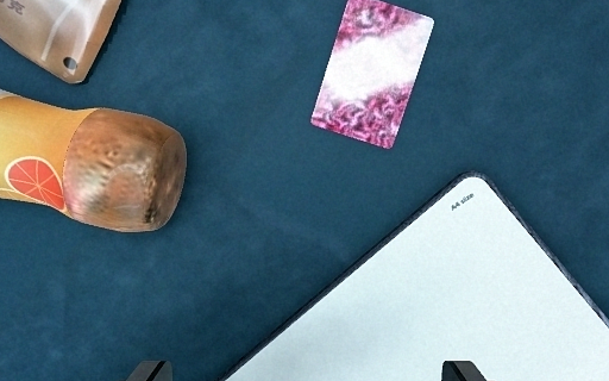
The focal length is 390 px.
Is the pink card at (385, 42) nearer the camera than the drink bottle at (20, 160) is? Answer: No.
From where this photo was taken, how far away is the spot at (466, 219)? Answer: 252 millimeters.
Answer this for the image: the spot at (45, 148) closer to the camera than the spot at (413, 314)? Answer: Yes.
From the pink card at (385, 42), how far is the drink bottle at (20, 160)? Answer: 215 millimeters.
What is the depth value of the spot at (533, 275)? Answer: 255 millimeters.
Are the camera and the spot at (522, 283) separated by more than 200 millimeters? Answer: Yes.
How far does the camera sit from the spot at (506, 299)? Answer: 257 millimeters.
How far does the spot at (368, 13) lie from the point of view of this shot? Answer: 245 millimeters.
